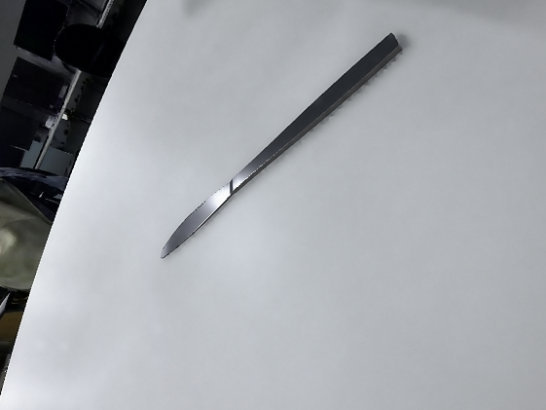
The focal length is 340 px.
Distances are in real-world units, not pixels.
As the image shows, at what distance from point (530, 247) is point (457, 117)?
4.7 centimetres

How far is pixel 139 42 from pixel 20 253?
1.006 m

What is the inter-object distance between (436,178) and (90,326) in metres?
0.348

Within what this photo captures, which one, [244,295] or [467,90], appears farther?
[244,295]

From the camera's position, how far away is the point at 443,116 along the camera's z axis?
11.6cm

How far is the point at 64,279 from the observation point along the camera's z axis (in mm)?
500

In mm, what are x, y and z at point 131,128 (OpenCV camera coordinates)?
(-200, -108, 479)

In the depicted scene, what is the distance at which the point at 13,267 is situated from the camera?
4.135 feet

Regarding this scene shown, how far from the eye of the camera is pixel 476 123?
10.7 centimetres

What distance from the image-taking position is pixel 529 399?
0.077m

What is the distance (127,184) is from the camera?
39.7 cm

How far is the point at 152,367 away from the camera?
212 mm

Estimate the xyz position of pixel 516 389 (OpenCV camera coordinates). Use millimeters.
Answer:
(56, 42, 79)

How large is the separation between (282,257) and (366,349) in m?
0.055

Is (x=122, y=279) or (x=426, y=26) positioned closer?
(x=426, y=26)

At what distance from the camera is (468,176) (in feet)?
0.339

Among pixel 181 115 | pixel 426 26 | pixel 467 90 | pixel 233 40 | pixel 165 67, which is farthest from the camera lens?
pixel 165 67
